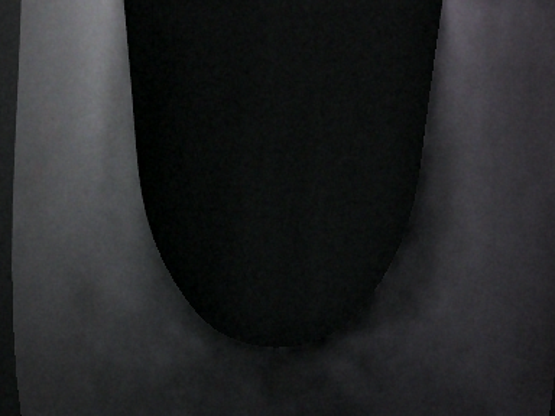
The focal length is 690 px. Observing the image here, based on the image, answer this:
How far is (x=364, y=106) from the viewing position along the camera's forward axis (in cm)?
11.7

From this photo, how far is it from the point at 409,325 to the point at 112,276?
0.043m

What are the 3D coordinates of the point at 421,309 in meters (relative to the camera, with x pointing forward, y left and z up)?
(0.098, -0.021, -0.015)

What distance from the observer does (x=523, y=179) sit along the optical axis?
0.066 meters

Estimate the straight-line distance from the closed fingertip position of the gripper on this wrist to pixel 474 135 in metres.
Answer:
0.024

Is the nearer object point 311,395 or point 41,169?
point 41,169

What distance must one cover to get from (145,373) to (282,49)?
5.4 centimetres

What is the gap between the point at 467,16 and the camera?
0.299 feet

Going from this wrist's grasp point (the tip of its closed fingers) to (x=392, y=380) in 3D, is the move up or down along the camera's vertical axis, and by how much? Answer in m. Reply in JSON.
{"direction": "down", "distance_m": 0.032}

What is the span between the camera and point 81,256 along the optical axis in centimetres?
7.6

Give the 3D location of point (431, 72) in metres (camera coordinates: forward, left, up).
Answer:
(0.121, -0.027, 0.024)

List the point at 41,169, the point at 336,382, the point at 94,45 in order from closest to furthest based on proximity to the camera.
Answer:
the point at 41,169 → the point at 94,45 → the point at 336,382

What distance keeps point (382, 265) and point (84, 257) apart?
0.227 feet

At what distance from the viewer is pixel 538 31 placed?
0.203ft

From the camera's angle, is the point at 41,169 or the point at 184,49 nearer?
the point at 41,169

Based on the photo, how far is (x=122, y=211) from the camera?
0.104 meters

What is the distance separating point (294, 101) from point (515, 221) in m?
0.054

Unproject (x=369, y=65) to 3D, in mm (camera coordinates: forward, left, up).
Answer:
(115, -15, 24)

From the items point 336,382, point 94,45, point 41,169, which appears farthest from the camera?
point 336,382

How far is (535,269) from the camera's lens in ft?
0.200

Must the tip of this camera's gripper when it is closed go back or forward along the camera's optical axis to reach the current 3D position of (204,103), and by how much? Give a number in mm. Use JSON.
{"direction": "forward", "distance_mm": 35}

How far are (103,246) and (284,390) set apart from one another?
4.1 cm

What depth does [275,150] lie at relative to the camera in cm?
11.7

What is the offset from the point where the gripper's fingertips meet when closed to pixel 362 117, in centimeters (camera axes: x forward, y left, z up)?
(3.7, -1.4, 0.7)

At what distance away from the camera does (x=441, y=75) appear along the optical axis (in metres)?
0.111

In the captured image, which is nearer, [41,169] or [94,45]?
[41,169]

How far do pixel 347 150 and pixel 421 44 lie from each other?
0.022m
